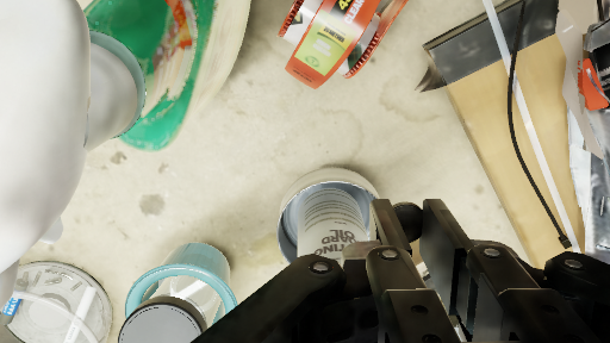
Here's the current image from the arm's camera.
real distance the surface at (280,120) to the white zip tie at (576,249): 25.6 cm
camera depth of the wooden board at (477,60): 33.9 cm
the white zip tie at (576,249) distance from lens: 38.9 cm
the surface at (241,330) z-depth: 9.8 cm
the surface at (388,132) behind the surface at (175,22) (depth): 19.6 cm
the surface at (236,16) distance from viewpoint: 28.4 cm
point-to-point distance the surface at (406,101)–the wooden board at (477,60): 5.8 cm
